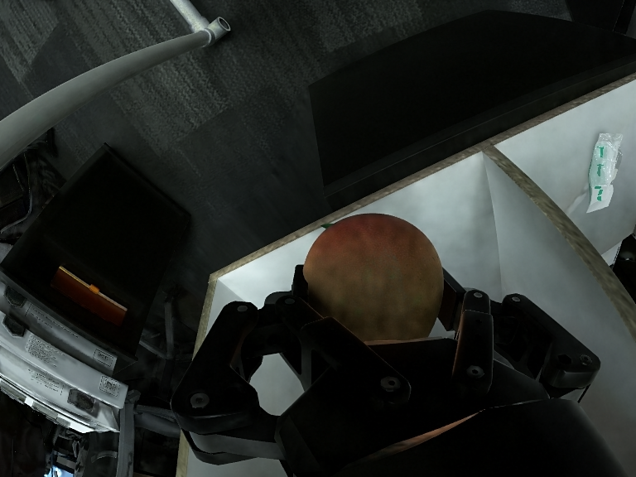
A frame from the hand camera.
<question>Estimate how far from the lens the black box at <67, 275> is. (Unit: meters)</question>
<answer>0.45 meters.</answer>
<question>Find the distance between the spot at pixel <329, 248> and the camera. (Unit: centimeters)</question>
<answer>13 centimeters.</answer>
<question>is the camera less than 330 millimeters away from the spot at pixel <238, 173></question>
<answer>No.</answer>
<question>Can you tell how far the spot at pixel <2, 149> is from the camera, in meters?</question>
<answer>0.12 meters.</answer>
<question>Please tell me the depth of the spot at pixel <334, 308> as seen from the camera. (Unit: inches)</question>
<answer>5 inches.</answer>
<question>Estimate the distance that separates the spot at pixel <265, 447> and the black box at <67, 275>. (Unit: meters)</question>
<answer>0.63 meters.</answer>
